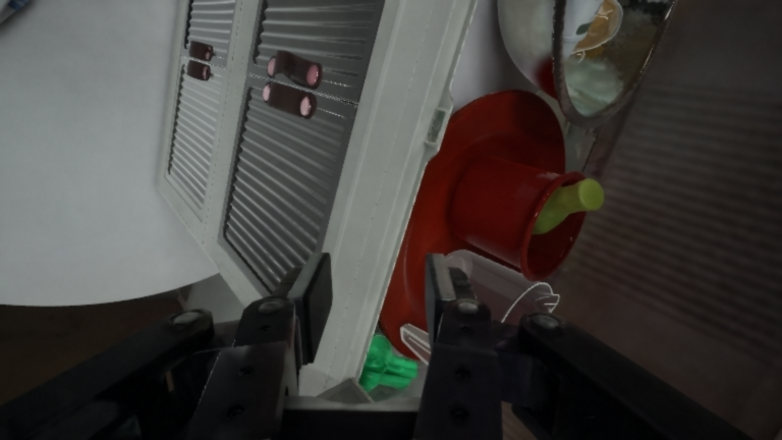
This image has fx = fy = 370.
Which one, up or down in the camera frame, makes the tool point straight at the spot at pixel (760, 426)?
Down
how much the gripper must go left-right, up-down and front-back for touching the spot at pixel (465, 68)? I need it in mm.
63 mm to the right, then 93 mm up, then 174 mm forward
How far ahead along the tool axis is the red mug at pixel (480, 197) from the TCP? I need it in mm.
Approx. 157 mm
in gripper-cam coordinates, is the spot at pixel (380, 52) an up move or a down move?
Up
What's the distance from my viewpoint to the spot at pixel (760, 426)? I need it in mm.
Approx. 313 mm
Looking at the image, is the red mug situated on the gripper's left or right?
Right
Along the gripper's pointing direction, how far is the fingertip plane from the spot at pixel (380, 52)? I need it in mm.
Approx. 133 mm
